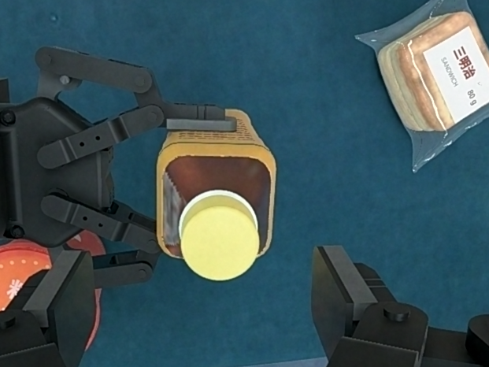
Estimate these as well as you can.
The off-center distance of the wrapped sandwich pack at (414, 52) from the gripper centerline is 6.6 inches to the right.
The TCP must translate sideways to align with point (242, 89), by 1.3 inches to the right.
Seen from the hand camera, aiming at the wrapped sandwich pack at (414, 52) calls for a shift up.
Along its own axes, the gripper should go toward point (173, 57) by 1.2 inches to the left and 1.6 inches up.
